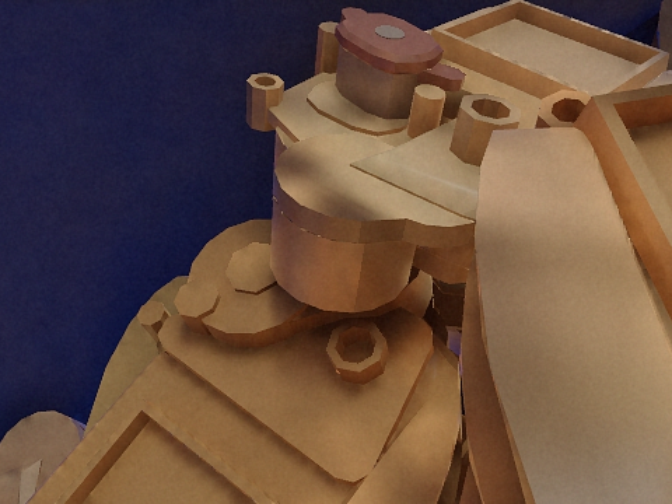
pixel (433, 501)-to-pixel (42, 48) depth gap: 0.036 m
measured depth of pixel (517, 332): 0.058 m
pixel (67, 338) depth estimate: 0.210 m
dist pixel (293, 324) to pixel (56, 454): 0.112 m
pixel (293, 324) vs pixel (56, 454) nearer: pixel (293, 324)
